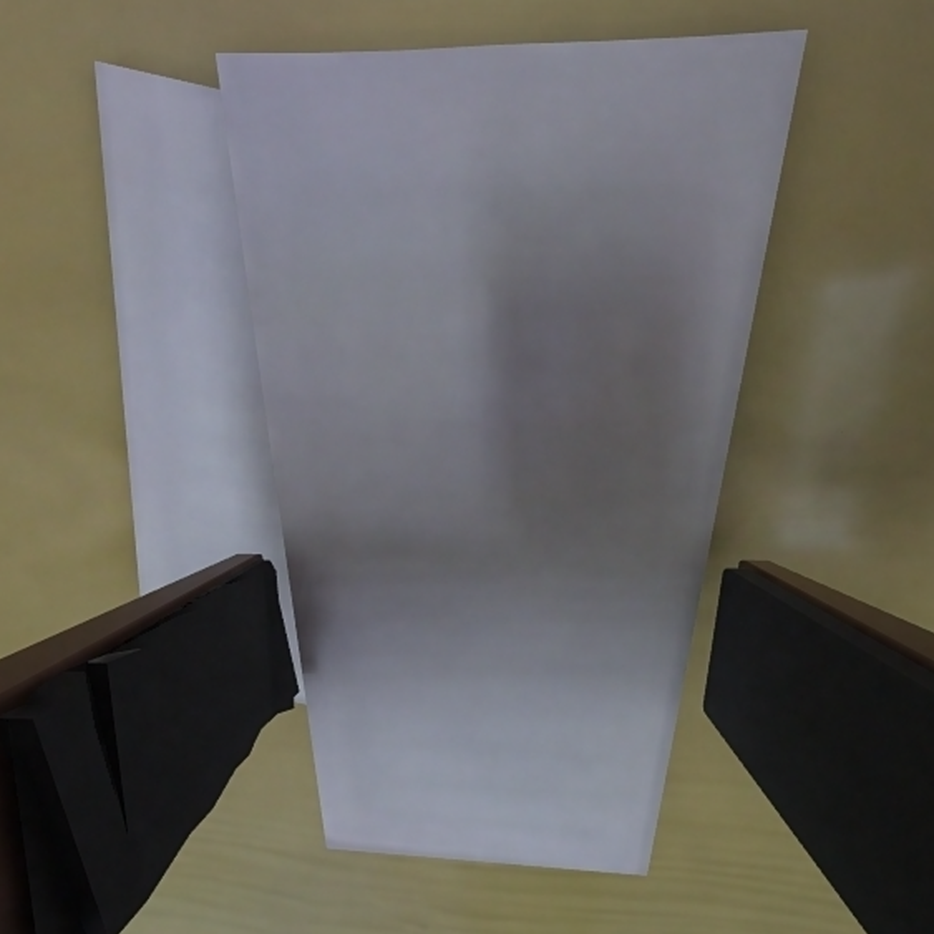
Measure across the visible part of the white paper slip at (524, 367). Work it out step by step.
Actual size ≈ 13.6 cm
Endpoints: (511, 44), (545, 867)
Apparent size = √((545 − 511)² + (867 − 44)²) = 824 px
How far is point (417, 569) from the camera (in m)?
0.07
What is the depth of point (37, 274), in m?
0.09
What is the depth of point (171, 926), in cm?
15.8
